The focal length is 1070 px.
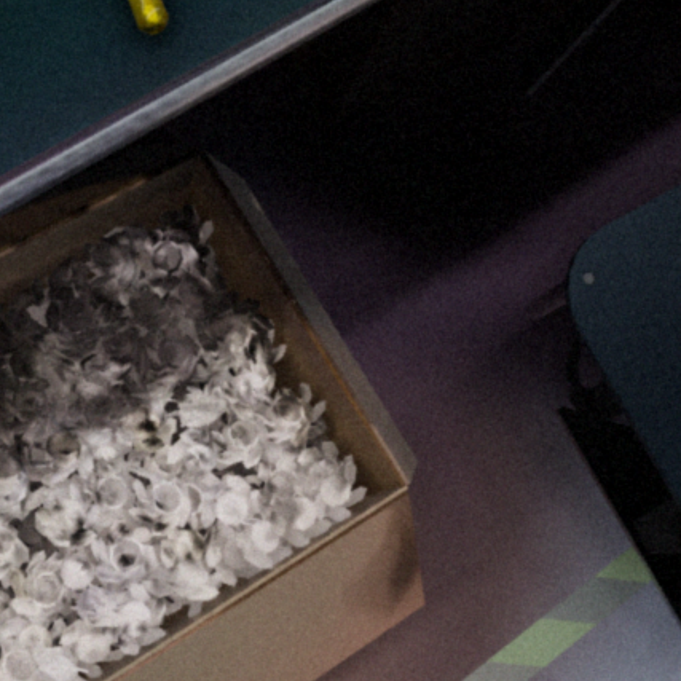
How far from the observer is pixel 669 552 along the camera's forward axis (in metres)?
1.051

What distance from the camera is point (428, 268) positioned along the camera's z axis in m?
1.239

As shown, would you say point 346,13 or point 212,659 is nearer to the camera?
point 346,13

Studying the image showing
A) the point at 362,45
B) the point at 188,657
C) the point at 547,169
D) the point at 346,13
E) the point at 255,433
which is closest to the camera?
the point at 346,13

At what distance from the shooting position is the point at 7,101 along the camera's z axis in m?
0.400

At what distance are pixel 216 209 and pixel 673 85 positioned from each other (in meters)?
0.741

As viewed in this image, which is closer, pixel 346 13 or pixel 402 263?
pixel 346 13

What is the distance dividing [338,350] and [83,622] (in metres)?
0.306

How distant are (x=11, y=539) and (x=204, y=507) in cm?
15.0

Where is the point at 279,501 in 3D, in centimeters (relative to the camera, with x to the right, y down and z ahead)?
(-4.8, 12.7, 84.0)

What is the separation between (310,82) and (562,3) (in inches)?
14.29

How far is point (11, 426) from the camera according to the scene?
2.829 ft

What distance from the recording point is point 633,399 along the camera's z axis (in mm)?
983

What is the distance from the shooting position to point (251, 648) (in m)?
0.830

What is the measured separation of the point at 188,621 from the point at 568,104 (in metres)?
0.826

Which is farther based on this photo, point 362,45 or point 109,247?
point 362,45

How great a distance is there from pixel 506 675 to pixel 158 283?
0.600 metres

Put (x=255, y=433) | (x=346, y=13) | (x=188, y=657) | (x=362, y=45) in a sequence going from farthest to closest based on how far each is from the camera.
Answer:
(x=362, y=45), (x=255, y=433), (x=188, y=657), (x=346, y=13)

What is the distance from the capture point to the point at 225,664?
2.695 feet

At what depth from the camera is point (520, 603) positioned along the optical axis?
1.181m

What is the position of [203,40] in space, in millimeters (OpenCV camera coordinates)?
(-54, -119, 425)

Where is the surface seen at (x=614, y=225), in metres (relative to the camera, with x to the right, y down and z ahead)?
(0.255, -0.107, 1.017)

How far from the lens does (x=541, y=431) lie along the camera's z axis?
1230mm
